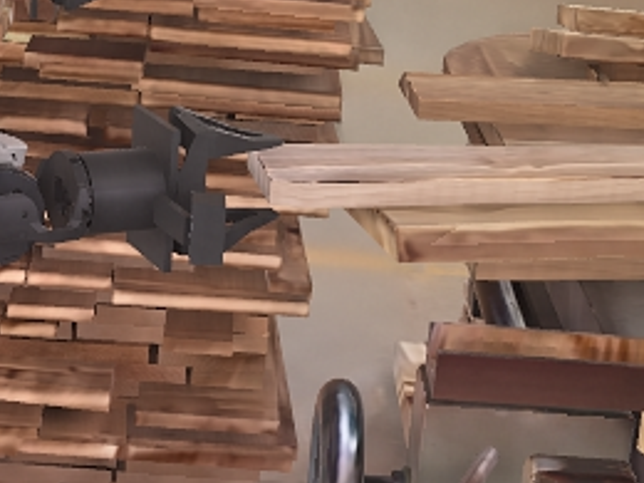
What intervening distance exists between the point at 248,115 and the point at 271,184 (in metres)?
0.601

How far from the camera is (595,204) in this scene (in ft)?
4.481

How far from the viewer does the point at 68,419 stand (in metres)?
2.035

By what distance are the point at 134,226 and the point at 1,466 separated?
0.904 metres

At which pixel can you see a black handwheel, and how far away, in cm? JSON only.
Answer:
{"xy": [340, 444], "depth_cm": 111.1}

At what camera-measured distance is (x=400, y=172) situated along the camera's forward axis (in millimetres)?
1333

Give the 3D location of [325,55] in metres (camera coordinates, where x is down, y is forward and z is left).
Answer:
(-0.184, 1.828, -0.004)

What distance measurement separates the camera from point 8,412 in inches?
79.33

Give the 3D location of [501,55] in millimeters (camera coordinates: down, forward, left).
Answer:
(-201, 2008, -194)

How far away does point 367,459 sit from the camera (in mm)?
3049

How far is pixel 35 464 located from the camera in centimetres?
209.2

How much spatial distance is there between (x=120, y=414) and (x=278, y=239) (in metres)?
0.277

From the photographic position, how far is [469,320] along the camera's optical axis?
3.103 metres

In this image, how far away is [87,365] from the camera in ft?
6.671

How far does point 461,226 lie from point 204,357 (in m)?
0.796
